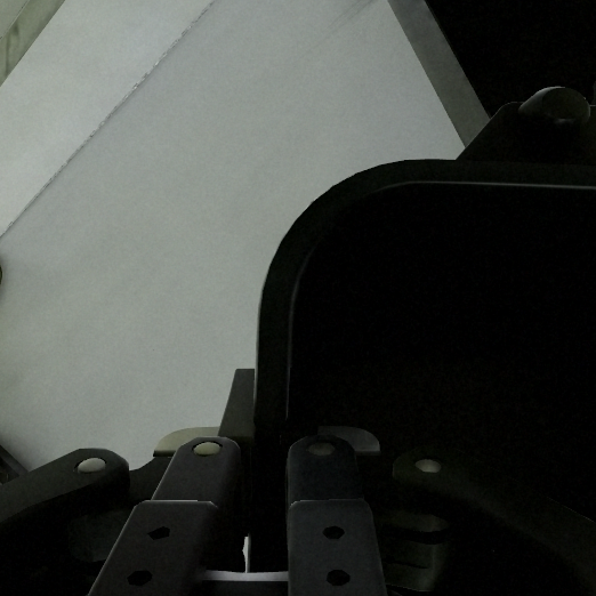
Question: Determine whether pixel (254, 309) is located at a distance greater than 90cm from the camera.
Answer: no

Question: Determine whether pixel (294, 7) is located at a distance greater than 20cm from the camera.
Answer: yes

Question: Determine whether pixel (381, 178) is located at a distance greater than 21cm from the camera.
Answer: no

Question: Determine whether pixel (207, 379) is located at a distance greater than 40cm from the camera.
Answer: yes

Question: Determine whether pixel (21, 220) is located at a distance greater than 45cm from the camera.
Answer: yes

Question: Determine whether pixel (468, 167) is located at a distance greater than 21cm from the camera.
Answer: no

